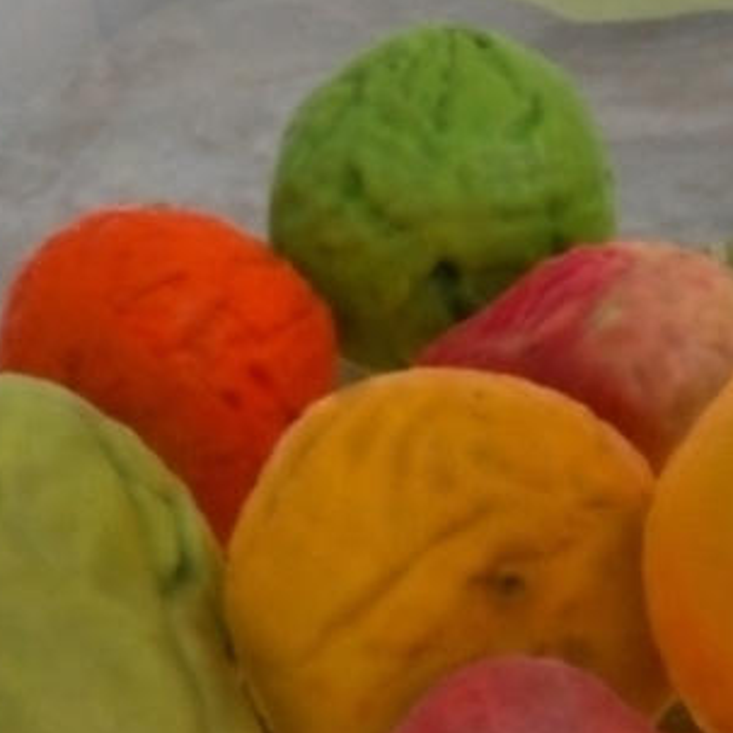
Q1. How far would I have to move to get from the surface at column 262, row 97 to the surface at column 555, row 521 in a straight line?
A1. 36.0 centimeters

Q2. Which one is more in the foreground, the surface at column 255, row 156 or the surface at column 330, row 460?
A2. The surface at column 330, row 460

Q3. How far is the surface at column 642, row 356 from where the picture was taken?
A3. 27.5 centimeters

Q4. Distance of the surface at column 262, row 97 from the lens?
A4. 57.8 centimeters

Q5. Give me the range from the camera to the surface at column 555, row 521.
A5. 24.0 centimeters

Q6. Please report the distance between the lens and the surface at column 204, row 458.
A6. 31.1 centimeters

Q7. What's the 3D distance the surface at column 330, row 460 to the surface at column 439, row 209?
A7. 9.9 centimeters

